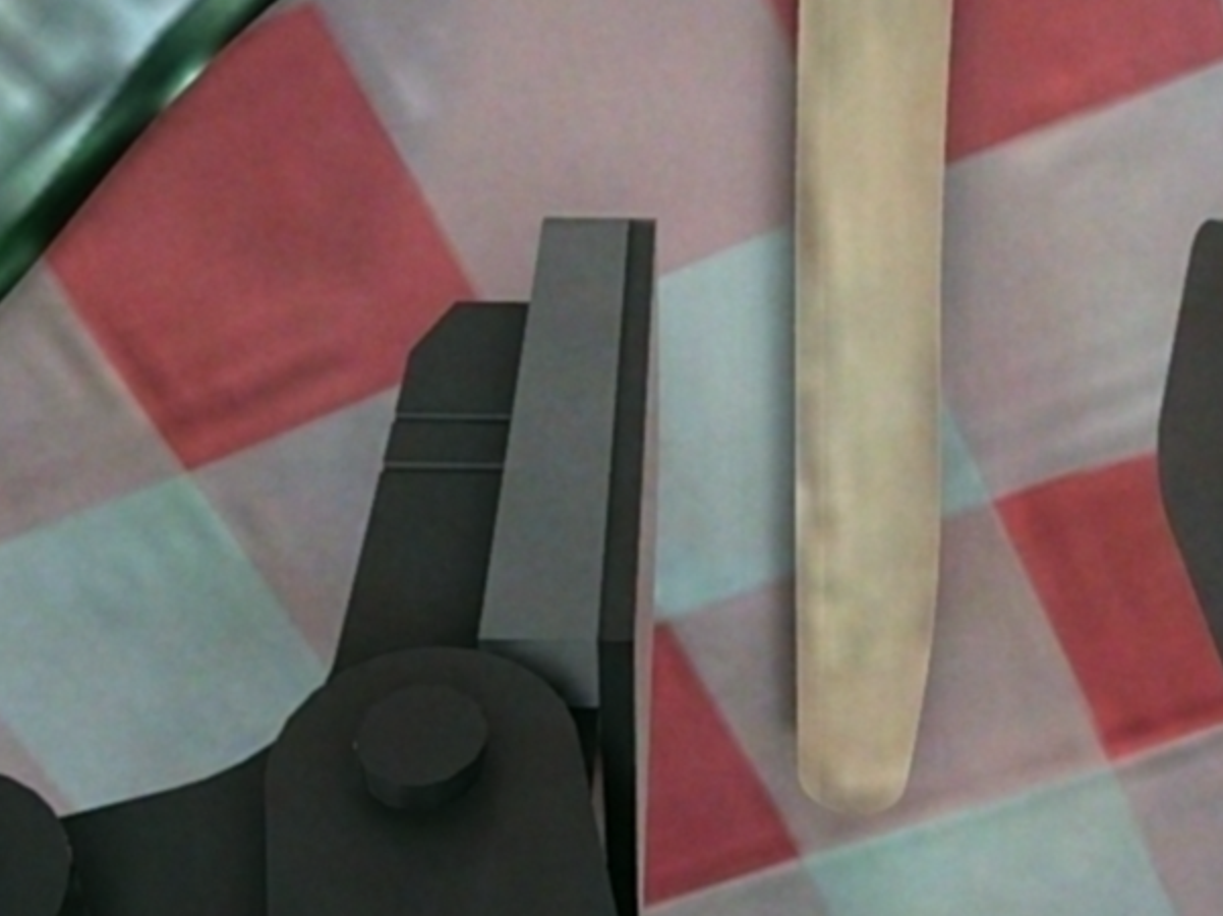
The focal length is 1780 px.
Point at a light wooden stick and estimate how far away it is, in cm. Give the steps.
Position in the image: (892, 149)
Opposite edges: (797, 136), (944, 142)
Size in pixels = sqrt((944 - 797)**2 + (142 - 136)**2) = 147 px
Actual size ~ 1.4 cm
Depth = focal length * actual size / size in pixels = 1780 * 1.4 / 147 = 17.0 cm
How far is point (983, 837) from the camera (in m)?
0.219
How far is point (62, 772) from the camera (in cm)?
21.8
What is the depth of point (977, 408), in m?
0.192
